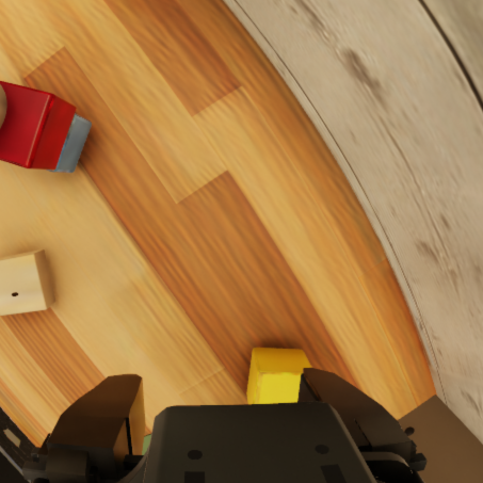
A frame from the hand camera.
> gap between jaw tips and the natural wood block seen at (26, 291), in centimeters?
Around 11.8 cm, I'd say.
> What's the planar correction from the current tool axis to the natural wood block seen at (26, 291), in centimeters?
It's 9.6 cm to the left and 1.9 cm up.
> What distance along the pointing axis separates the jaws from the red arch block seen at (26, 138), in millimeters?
21 mm.
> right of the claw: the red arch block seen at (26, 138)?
No.
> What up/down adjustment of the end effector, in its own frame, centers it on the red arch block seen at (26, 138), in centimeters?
It's 8.9 cm up.
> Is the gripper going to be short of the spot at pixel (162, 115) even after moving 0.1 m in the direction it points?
No.
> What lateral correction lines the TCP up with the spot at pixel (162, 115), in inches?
Something like 1.0 in to the left.
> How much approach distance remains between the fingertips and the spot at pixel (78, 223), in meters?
The spot at pixel (78, 223): 0.079 m.
